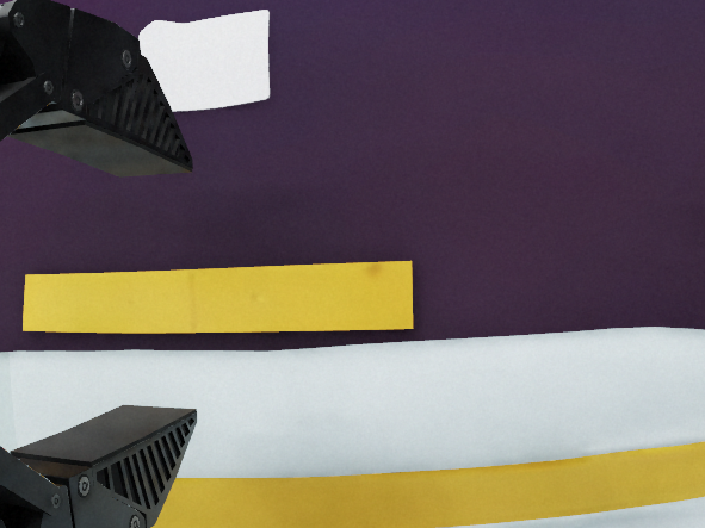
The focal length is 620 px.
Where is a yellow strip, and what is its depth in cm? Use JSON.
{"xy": [357, 292], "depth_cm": 23.1}
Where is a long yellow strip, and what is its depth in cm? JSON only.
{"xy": [472, 497], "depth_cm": 22.8}
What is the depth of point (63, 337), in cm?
23.6
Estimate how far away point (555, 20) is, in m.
0.23
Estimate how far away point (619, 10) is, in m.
0.23
